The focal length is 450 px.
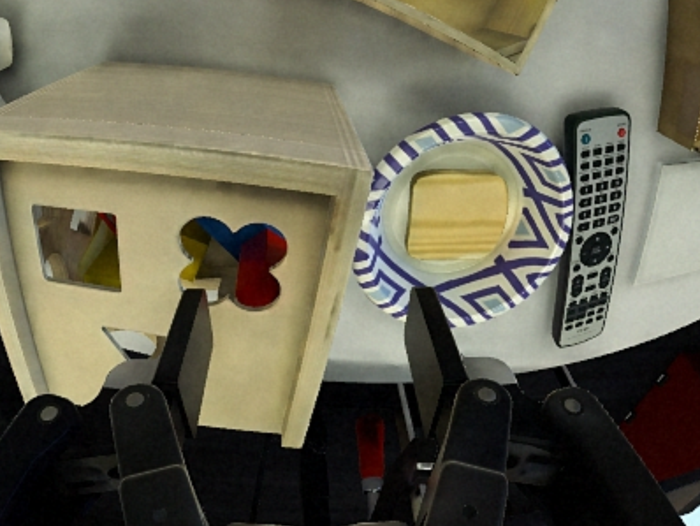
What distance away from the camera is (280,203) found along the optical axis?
146mm

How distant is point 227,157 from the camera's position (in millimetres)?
123

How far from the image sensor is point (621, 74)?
25.8 centimetres

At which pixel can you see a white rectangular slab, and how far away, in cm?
(681, 213), 31.9 cm

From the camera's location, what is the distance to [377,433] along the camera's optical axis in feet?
1.345

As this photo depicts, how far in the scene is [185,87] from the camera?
7.20 inches

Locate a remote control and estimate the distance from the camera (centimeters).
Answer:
[581, 296], 33.4 centimeters

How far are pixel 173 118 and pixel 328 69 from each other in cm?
13.0

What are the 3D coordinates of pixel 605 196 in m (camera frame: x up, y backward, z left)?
(0.046, -0.284, -0.182)

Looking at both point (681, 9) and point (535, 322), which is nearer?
point (681, 9)

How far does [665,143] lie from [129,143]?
1.197ft

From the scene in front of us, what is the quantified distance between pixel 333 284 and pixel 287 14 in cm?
16.3

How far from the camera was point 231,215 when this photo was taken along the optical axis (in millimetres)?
146

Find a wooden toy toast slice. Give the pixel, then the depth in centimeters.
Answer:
(449, 211), 29.0 centimeters

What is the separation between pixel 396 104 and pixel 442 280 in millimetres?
130

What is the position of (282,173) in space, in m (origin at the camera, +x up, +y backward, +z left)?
(0.026, -0.128, 0.019)

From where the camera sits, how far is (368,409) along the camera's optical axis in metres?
1.462

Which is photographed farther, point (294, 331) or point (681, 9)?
point (681, 9)

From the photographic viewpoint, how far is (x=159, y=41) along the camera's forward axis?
0.219 meters
